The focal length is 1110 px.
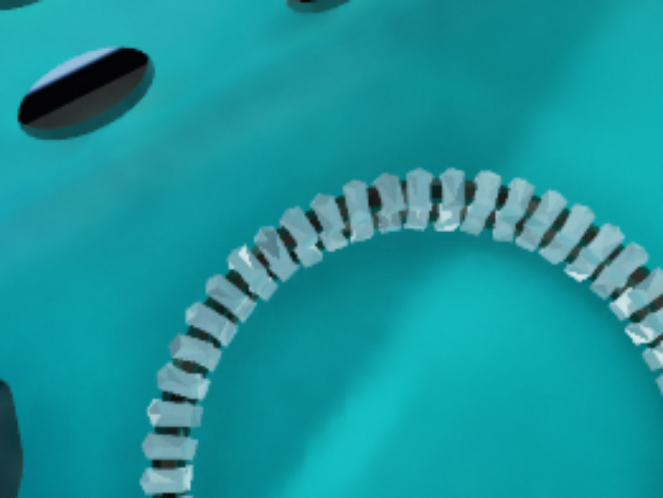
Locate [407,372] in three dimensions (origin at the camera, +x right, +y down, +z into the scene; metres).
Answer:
(0.009, 0.014, 0.129)

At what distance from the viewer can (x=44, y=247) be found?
130mm

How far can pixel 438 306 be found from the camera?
131mm

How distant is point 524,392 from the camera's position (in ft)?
0.425

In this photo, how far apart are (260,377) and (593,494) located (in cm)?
4.1

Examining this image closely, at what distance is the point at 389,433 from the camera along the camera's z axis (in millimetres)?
128

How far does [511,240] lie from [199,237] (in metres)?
0.037

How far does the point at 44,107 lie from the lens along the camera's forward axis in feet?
0.409

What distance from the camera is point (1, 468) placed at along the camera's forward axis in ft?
0.348

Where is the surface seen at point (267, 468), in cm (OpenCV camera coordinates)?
(-0.7, 2.5, 12.7)

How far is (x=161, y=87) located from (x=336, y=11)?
0.073 ft

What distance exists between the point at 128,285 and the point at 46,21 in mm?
37

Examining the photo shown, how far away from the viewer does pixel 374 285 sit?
131mm

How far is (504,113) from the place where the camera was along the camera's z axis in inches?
5.33

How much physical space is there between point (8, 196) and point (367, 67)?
45mm

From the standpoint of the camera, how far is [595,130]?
0.444ft

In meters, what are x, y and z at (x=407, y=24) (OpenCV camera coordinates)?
(0.009, -0.028, 0.136)
